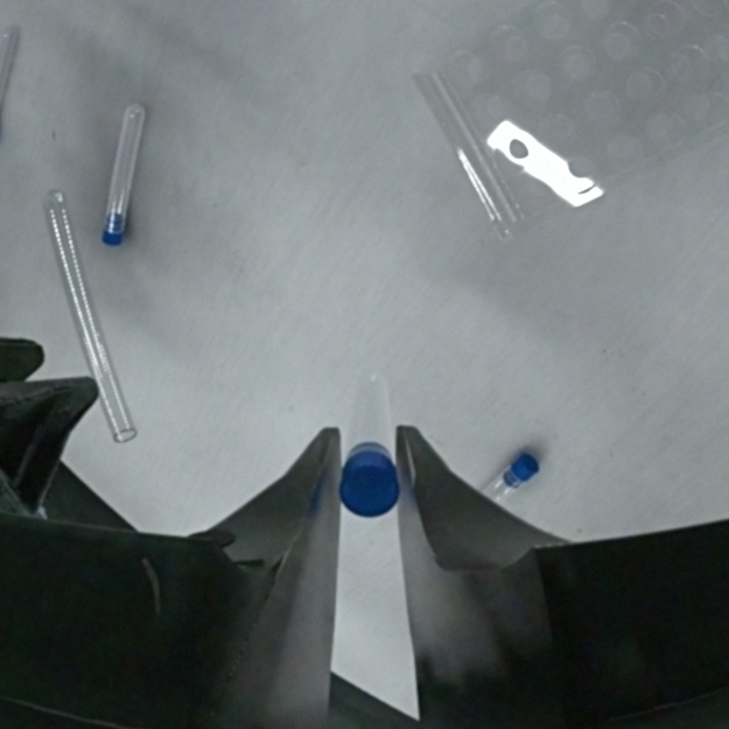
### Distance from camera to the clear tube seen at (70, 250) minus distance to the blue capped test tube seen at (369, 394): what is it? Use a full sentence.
From the camera, the clear tube seen at (70, 250) is more distant than the blue capped test tube seen at (369, 394) by 6.4 inches.

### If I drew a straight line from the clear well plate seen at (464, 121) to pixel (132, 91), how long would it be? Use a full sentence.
distance from the clear well plate seen at (464, 121) to pixel (132, 91) is roughly 7.8 inches

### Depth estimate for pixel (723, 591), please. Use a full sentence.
The distance between the lens and pixel (723, 591) is 1.2 inches.

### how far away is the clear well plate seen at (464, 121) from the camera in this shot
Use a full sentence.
The camera sees the clear well plate seen at (464, 121) at a depth of 7.8 inches.

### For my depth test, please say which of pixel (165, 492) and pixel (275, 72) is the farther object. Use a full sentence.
Looking at pixel (165, 492) and pixel (275, 72), the one further back is pixel (165, 492).

